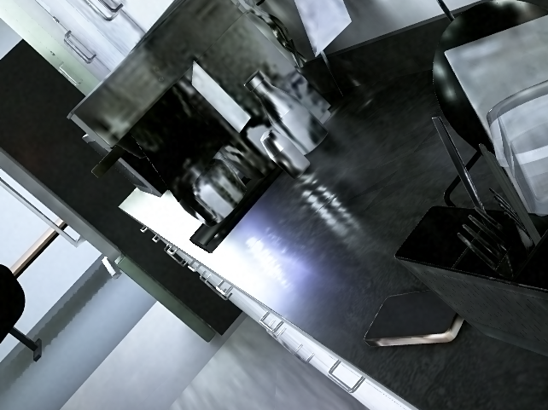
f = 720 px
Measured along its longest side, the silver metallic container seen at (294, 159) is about 12.6 cm.
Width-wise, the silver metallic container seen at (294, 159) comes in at 5.8 cm.
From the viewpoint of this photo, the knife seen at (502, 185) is 44.6 cm away.
